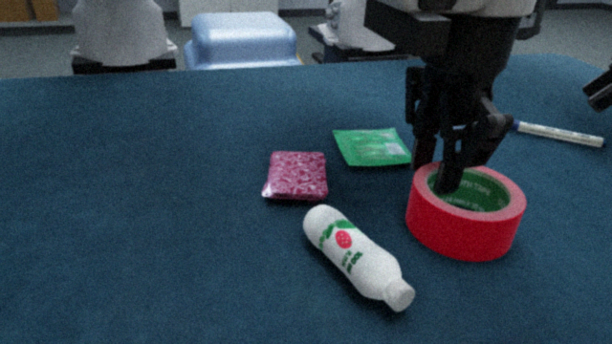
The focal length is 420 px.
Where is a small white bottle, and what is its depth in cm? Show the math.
Position in the image: (381, 270)
Endpoints: (336, 266), (363, 234)
Apparent size = sqrt((363 - 336)^2 + (266 - 234)^2) = 42 px
Physical size ≈ 3.4 cm
Distance from the camera = focal length * physical size / apparent size = 420 * 3.4 / 42 = 34.0 cm
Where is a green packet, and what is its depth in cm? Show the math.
Position in the image: (388, 143)
Endpoints: (339, 148), (405, 145)
Apparent size = sqrt((405 - 339)^2 + (148 - 145)^2) = 66 px
Physical size ≈ 8.8 cm
Distance from the camera = focal length * physical size / apparent size = 420 * 8.8 / 66 = 56.0 cm
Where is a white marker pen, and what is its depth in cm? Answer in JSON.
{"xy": [527, 127], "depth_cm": 60.2}
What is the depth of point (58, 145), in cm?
51.8
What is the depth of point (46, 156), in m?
0.50
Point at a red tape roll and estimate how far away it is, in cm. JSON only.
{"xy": [484, 241], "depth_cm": 36.4}
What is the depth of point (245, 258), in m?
0.37
